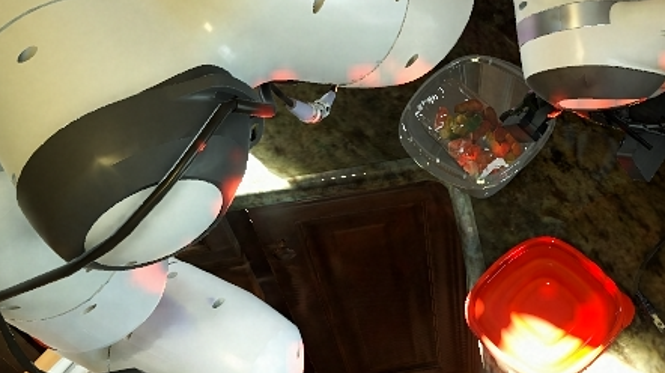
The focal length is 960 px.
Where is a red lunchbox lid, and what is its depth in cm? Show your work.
Location: (560, 330)
Opposite edges: (495, 261), (595, 361)
Span in the image = √((595 − 495)² + (361 − 261)²) = 141 px
Actual span ≈ 16.0 cm
Distance = focal length × actual span / span in the image = 960 × 16.0 / 141 = 108.9 cm
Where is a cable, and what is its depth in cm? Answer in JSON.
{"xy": [655, 313], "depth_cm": 104.9}
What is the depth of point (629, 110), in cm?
88.6
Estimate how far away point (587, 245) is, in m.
1.11
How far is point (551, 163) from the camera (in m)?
1.17
